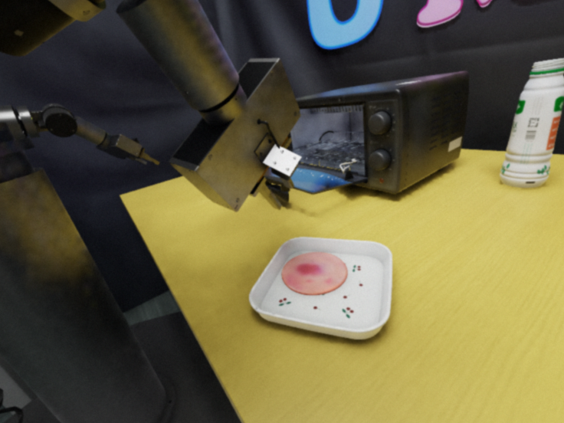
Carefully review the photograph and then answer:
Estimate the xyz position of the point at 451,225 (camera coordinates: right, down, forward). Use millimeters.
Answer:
(252, 21, 390)

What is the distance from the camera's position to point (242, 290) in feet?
1.09

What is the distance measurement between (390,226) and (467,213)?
123mm

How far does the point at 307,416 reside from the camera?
19.3cm

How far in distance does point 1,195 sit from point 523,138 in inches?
29.95

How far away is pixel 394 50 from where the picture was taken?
856 millimetres

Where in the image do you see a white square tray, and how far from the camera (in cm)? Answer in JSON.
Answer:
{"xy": [273, 302], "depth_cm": 29.9}

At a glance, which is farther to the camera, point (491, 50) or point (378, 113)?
point (491, 50)

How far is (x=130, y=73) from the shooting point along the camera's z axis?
3.902ft

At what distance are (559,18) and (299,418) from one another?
0.92 m

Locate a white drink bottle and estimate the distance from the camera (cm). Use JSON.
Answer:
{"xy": [539, 145], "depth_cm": 42.5}

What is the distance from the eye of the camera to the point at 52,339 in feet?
1.26

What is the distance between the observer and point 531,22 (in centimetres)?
61.8

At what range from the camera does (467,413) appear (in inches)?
7.10

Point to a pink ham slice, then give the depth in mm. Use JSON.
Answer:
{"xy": [308, 270], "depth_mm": 336}

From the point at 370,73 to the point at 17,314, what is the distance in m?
1.10

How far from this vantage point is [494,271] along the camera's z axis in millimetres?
294

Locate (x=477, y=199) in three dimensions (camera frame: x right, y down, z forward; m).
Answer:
(0.334, -0.020, 0.450)

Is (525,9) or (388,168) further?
(525,9)

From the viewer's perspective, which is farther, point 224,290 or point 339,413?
point 224,290
